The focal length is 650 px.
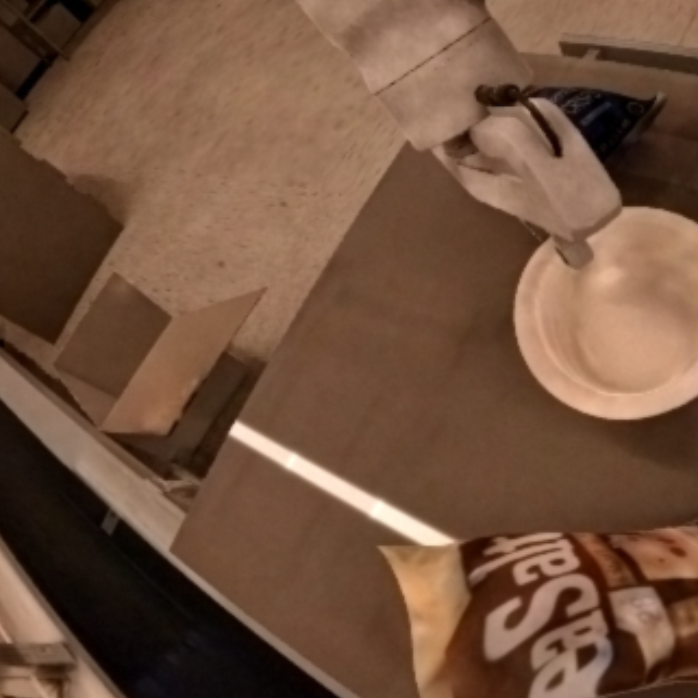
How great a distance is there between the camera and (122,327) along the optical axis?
6.663 feet

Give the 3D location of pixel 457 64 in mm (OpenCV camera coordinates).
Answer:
(56, -160, 333)

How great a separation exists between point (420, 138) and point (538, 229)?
4.58 inches

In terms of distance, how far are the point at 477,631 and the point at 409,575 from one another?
60 millimetres

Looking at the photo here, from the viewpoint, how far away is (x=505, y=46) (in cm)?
34.3

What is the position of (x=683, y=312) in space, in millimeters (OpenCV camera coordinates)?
(223, -31, 394)

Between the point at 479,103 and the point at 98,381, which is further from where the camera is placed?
the point at 98,381

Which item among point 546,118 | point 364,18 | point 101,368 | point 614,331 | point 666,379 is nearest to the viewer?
point 546,118

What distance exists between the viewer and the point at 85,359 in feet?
6.495

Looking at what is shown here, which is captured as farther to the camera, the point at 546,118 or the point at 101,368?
the point at 101,368

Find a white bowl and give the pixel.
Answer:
(629,351)

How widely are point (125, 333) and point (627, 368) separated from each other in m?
1.888

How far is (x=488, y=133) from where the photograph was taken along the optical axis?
32.7cm

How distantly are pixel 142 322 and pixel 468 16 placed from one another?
1900 mm

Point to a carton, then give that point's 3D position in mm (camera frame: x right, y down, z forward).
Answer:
(125, 372), at (-757, 63, 2103)

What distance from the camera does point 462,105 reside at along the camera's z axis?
34.4 centimetres

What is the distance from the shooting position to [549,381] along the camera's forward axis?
37.5 centimetres

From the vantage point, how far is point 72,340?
192.1 cm

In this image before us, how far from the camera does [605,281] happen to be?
42.7 centimetres
